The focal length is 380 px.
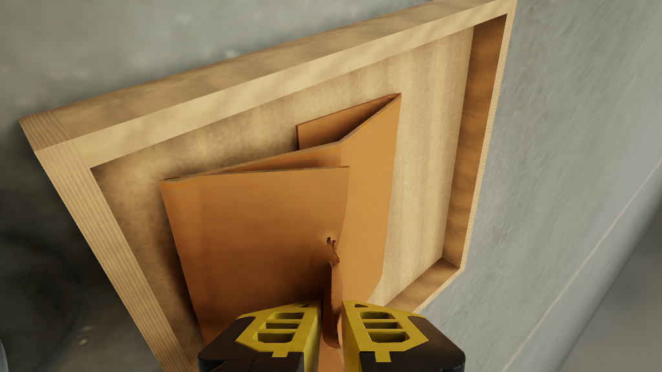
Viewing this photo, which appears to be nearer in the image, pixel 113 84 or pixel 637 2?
pixel 113 84

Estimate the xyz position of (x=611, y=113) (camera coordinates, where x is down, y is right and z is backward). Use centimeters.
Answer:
(-10.1, 39.2, -53.5)

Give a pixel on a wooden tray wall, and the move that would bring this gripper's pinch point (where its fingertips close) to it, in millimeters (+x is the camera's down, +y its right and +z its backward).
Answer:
[499,33], offset (-131, 87, -42)

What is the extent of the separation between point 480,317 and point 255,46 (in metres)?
0.48

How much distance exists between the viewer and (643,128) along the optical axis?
2.539ft

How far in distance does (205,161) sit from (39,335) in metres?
0.08

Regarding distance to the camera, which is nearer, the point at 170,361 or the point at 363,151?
the point at 170,361

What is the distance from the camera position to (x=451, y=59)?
204mm

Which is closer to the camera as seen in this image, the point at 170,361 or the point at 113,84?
the point at 113,84

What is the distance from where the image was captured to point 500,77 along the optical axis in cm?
21.3

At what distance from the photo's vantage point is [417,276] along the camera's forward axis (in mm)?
291

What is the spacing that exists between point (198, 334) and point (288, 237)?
6.7cm

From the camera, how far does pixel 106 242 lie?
0.10m

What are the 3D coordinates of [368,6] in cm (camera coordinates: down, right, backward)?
(-7.6, 1.6, -16.1)

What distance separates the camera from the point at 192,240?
128 mm

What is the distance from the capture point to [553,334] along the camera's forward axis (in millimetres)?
1235

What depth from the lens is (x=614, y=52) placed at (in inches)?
16.81

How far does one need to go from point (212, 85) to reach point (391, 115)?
0.09 m
